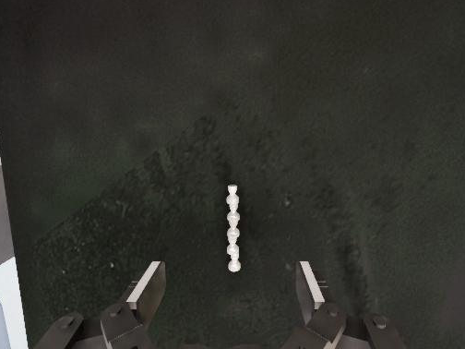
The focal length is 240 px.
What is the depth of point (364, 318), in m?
0.11
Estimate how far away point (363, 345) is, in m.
0.10
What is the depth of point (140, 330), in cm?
9.7
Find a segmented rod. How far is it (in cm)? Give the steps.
Location: (233, 214)
Edges: (232, 184), (234, 271)
Size in the image = √((234 - 232)² + (271 - 184)²) = 87 px
True size ≈ 8.0 cm
Distance from the camera = focal length × true size / size in the image = 240 × 8.0 / 87 = 22.1 cm
